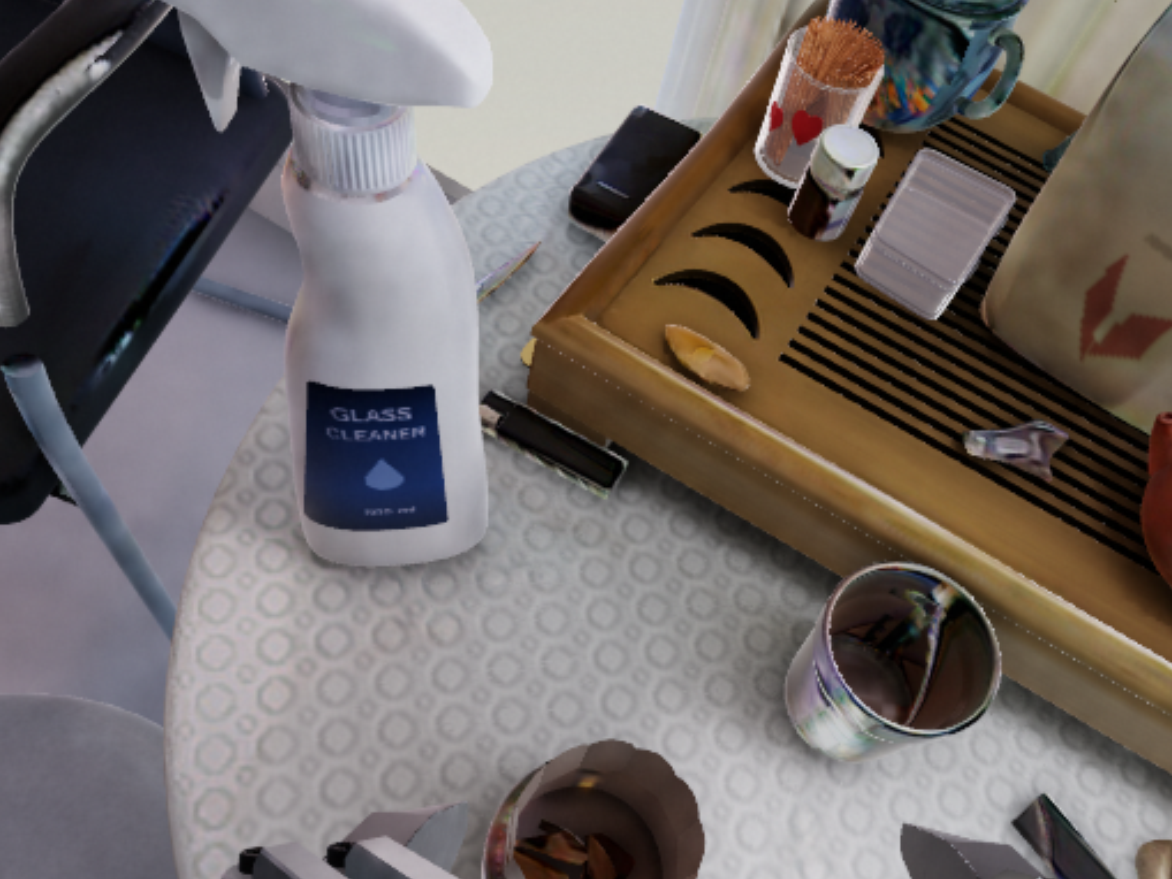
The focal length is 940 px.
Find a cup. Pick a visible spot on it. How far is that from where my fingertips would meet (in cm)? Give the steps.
Where the fingertips would meet: pixel (681, 812), depth ≈ 22.9 cm
Cup: pixel (896, 624), depth ≈ 40.9 cm
Forward = object depth - fingertip depth = 40.9 - 22.9 = 18.0 cm
Right of the fingertips ≈ 10.4 cm
Down from the fingertips ≈ -2.9 cm
Straight-line distance = √(forward² + right² + down²) = √(18.0² + 10.4² + (-2.9)²) = 21.0 cm
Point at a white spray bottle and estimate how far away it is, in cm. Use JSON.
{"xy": [371, 272], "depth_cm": 25.5}
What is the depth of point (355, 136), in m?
0.220
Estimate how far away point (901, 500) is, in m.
0.402
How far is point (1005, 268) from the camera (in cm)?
43.0
